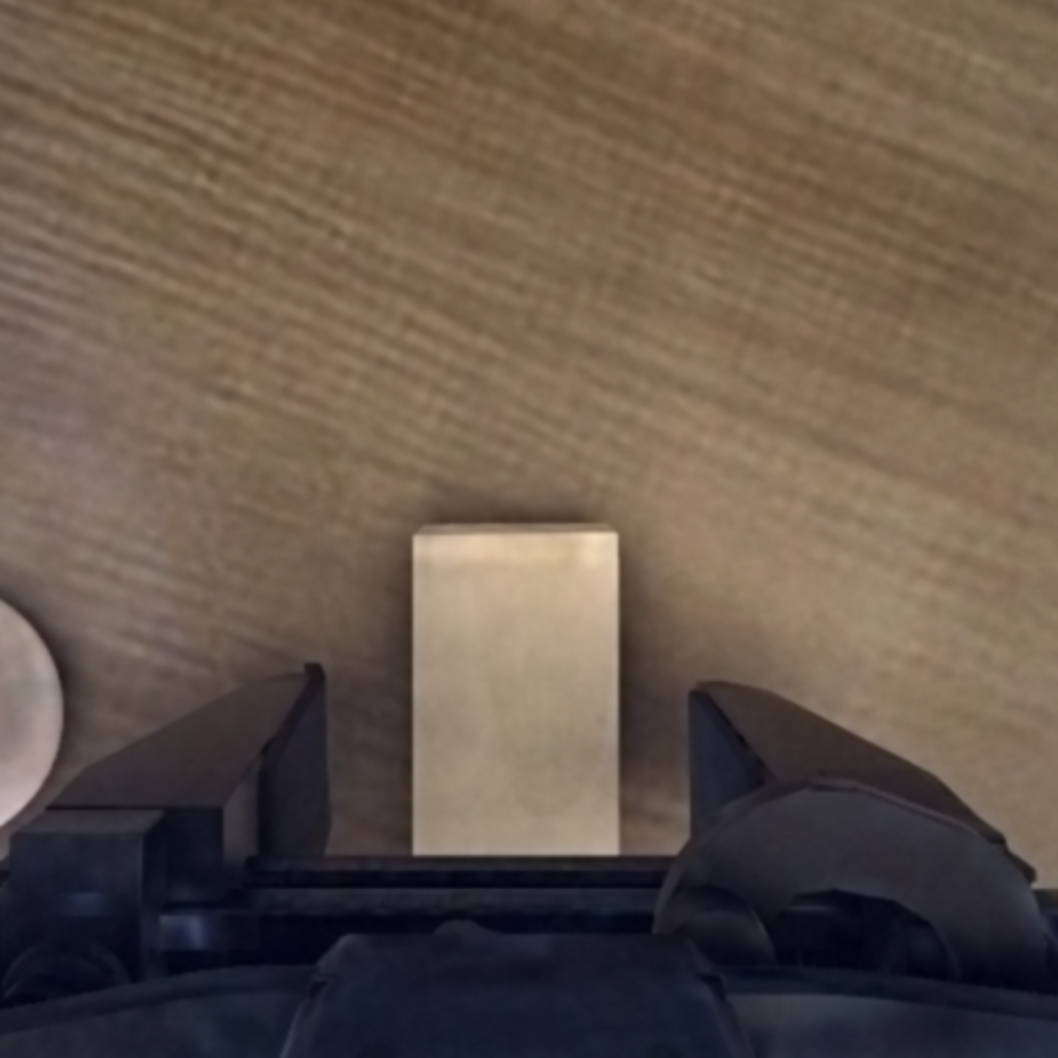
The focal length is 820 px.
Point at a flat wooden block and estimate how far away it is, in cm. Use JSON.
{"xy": [506, 716], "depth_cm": 11.8}
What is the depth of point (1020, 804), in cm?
13.1
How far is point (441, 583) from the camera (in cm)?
11.8
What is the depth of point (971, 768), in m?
0.131
